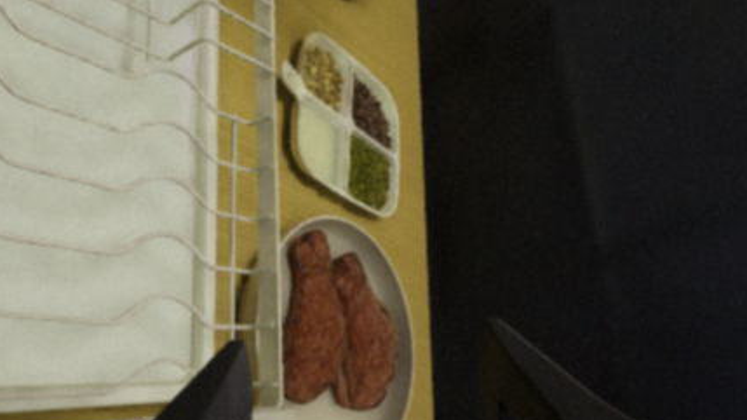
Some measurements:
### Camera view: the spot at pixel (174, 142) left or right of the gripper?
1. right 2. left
2.

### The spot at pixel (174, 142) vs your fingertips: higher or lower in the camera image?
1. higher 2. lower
1.

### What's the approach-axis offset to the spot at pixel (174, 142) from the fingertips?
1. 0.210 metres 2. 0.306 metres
2.

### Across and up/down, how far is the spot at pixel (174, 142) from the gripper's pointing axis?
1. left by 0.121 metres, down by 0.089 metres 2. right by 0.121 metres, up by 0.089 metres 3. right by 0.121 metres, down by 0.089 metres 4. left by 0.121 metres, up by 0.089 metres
1.

